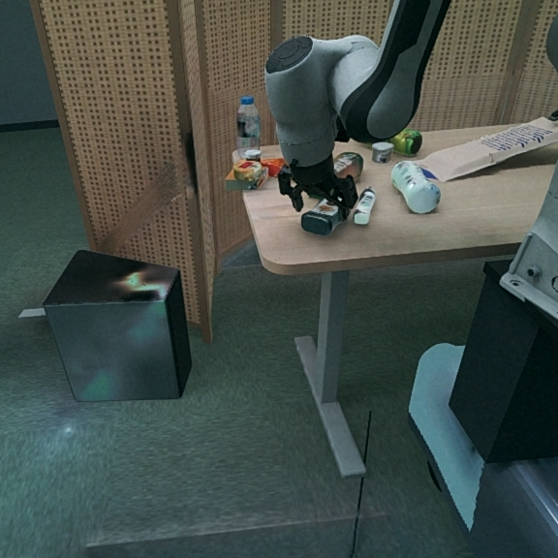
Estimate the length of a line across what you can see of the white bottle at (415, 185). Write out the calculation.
Physical size ≈ 5.5 cm
Edges: (404, 196), (425, 177)
Apparent size = √((425 - 404)² + (196 - 177)²) = 28 px
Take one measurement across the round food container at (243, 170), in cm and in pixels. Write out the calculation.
Physical size ≈ 6.7 cm
Edges: (233, 170), (261, 170)
Apparent size = 261 - 233 = 28 px
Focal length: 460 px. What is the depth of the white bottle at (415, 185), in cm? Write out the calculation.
Distance = focal length × physical size / apparent size = 460 × 5.5 / 28 = 90.4 cm
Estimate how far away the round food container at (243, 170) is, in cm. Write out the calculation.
Distance = focal length × physical size / apparent size = 460 × 6.7 / 28 = 110.1 cm
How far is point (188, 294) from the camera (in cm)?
171.8
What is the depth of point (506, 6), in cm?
183.9
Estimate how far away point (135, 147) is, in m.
1.47
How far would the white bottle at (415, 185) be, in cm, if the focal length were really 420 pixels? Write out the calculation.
Distance = focal length × physical size / apparent size = 420 × 5.5 / 28 = 82.5 cm
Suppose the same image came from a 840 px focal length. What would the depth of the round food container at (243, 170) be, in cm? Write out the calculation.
Distance = focal length × physical size / apparent size = 840 × 6.7 / 28 = 201.0 cm
